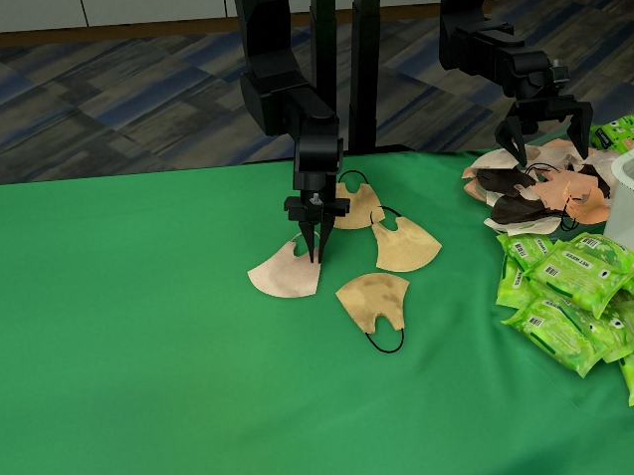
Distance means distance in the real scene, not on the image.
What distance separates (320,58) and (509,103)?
142.9 centimetres

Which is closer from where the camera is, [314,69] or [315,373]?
[315,373]

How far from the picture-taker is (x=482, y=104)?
2.759m

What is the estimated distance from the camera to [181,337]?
1063 mm

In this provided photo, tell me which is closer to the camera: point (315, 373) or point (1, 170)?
point (315, 373)

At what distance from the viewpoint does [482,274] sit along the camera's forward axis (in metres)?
1.140

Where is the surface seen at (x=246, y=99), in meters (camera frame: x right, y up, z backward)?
(-0.135, 0.265, -1.365)

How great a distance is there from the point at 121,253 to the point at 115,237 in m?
0.042

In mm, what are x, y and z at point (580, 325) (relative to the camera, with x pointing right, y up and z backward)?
(374, -124, -1012)

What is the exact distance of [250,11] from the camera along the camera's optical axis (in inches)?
49.58

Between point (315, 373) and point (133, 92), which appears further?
point (133, 92)

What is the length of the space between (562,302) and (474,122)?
5.681 ft

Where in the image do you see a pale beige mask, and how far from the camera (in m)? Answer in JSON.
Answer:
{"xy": [295, 270], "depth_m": 1.142}

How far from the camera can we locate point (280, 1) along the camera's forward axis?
1.260 meters

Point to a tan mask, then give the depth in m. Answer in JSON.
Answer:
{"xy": [372, 296], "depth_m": 1.102}

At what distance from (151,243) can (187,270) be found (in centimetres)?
9.3

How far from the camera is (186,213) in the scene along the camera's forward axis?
125.5 centimetres

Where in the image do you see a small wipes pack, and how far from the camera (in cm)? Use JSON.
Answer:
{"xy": [580, 276], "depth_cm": 103.7}

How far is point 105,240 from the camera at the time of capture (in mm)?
1212

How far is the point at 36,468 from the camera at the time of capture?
0.918 m
